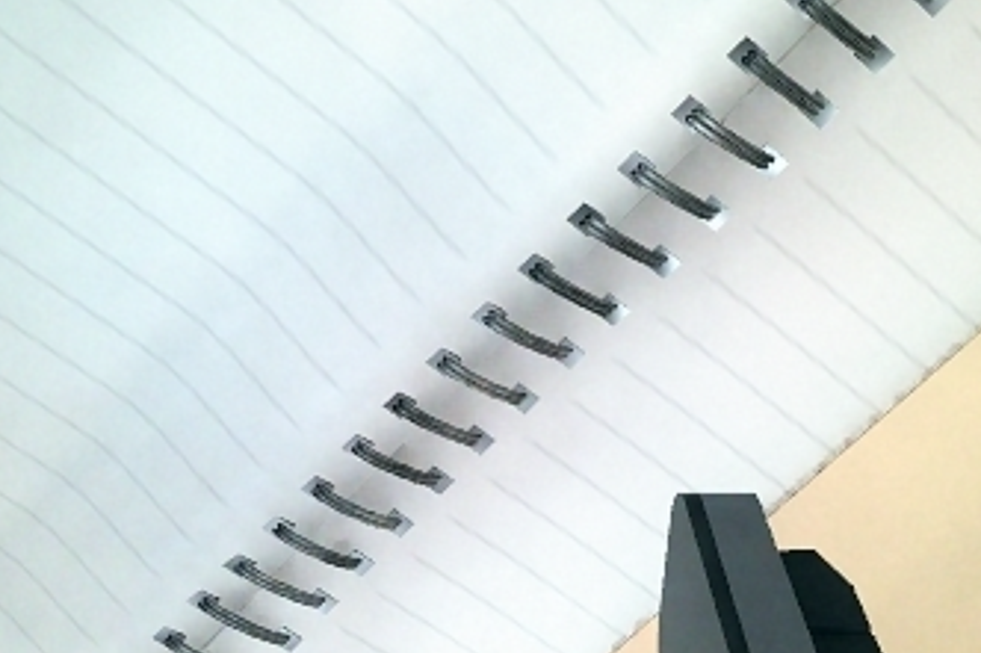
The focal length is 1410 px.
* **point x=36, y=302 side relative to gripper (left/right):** left
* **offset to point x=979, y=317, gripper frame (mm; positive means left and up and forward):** (-82, 1, 48)
